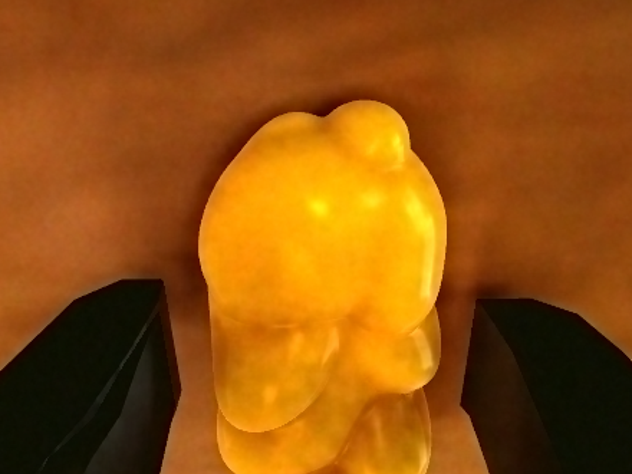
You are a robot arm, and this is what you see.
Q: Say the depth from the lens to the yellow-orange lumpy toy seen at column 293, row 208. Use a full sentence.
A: Relative to the camera, the yellow-orange lumpy toy seen at column 293, row 208 sits at a depth of 2.5 inches.
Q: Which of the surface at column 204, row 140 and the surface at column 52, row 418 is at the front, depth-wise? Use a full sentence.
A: From the camera's viewpoint, the closer of the surface at column 204, row 140 and the surface at column 52, row 418 is the surface at column 52, row 418.
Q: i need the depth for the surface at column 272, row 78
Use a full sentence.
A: The depth at the surface at column 272, row 78 is 3.1 inches.
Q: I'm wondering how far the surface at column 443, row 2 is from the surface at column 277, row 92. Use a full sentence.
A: The distance from the surface at column 277, row 92 to the surface at column 443, row 2 is 1.1 inches.
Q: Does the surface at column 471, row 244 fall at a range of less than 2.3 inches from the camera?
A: no
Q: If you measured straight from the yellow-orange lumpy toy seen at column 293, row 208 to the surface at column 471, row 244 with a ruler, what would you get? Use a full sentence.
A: The distance from the yellow-orange lumpy toy seen at column 293, row 208 to the surface at column 471, row 244 is 1.7 inches.
